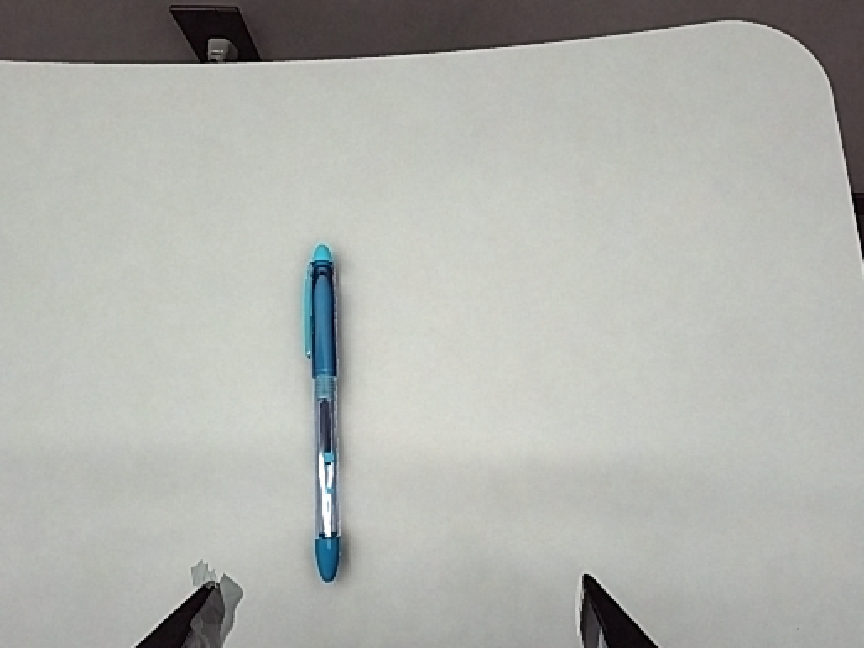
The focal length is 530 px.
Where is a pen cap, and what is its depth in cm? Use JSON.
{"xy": [321, 353], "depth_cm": 24.1}
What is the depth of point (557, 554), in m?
0.230
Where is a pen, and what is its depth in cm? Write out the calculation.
Pixel: (324, 393)
Edge pixels: (323, 376), (328, 582)
Size in the image = √((328 − 323)² + (582 − 376)²) = 206 px
Real size ≈ 8.7 cm
Depth = focal length × real size ÷ size in the image = 530 × 8.7 ÷ 206 = 22.4 cm
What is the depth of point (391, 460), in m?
0.242
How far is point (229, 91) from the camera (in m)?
0.293
